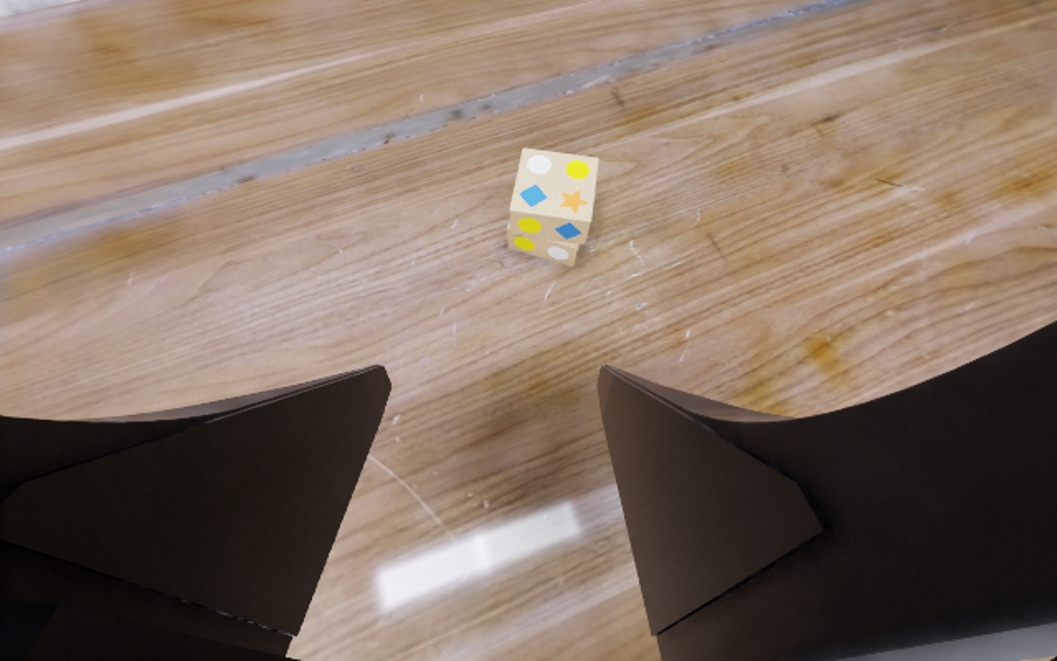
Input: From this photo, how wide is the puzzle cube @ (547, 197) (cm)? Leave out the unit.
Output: 4.9
